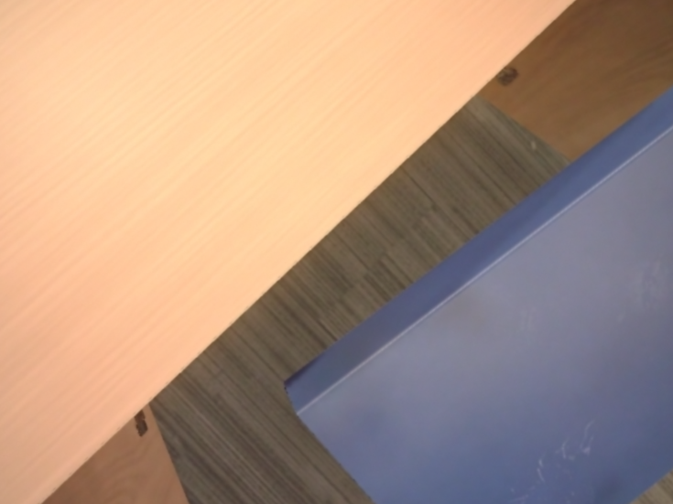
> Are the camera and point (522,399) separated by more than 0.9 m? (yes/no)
no
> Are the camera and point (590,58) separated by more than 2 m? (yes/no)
no
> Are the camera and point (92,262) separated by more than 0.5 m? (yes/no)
no
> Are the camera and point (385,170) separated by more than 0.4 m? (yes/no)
no
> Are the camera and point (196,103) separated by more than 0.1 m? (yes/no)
yes
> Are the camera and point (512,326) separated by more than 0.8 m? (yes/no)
no
